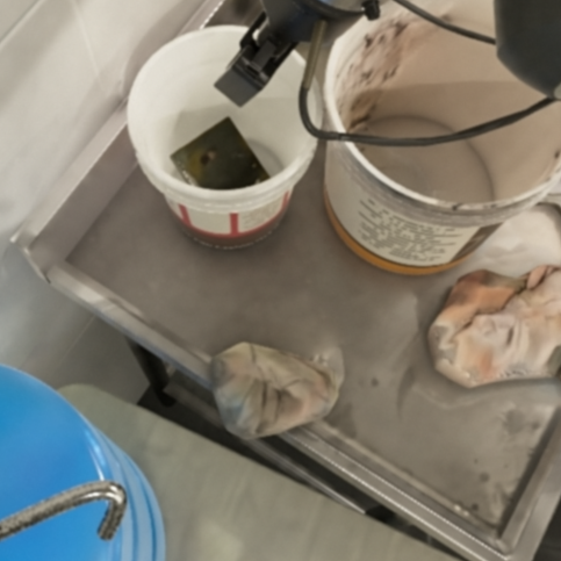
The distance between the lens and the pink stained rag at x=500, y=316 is 82.6 cm.
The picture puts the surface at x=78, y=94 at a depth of 74.1 cm.
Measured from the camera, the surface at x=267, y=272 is 88.4 cm away.
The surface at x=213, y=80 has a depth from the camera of 82.5 cm.
